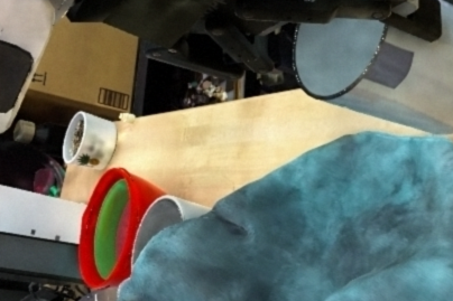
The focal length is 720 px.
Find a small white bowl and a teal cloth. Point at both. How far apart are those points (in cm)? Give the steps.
Small white bowl: pixel (100, 154), depth ≈ 106.9 cm
Teal cloth: pixel (386, 226), depth ≈ 54.4 cm
Gap in the image plane ≈ 32.0 cm
Depth gap = 106.9 − 54.4 = 52.5 cm
Straight-line distance = √(gap in the image plane² + depth gap²) = √(32.0² + 52.5²) = 61.5 cm
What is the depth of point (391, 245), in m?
0.53
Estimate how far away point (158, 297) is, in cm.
59.9
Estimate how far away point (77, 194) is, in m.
1.16
